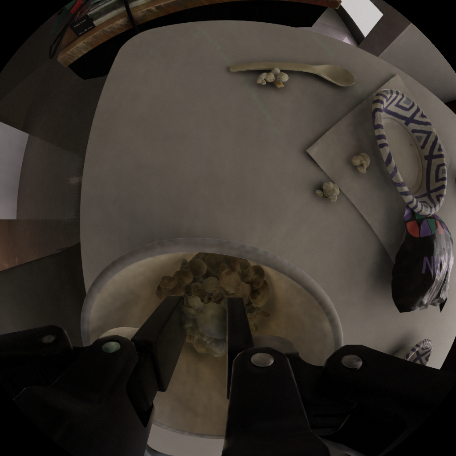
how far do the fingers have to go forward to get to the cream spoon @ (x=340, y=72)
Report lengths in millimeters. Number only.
76

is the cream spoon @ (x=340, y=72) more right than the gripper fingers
yes

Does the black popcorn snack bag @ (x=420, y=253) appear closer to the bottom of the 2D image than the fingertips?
no

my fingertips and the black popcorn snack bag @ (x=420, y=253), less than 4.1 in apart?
no

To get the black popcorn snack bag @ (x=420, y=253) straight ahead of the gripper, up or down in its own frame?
up

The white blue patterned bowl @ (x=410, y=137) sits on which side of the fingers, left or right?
right

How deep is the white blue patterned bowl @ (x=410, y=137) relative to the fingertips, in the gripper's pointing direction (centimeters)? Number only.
8

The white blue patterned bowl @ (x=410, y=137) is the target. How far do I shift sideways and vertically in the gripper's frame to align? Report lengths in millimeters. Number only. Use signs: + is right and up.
(255, 158)

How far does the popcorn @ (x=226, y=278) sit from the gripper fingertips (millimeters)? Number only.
24

